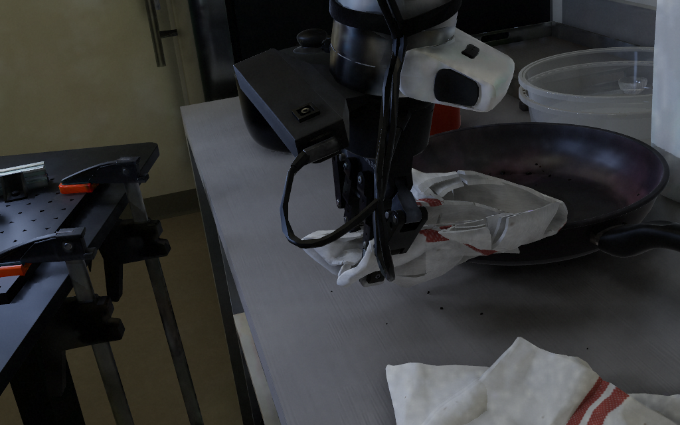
The spot at <269, 105> — depth in m? 0.535 metres
Need depth of the spot at <394, 85> from the camera. Answer in m. 0.501 metres
How far into the scene is the spot at <97, 151>, counting from the camera in m? 1.122 metres
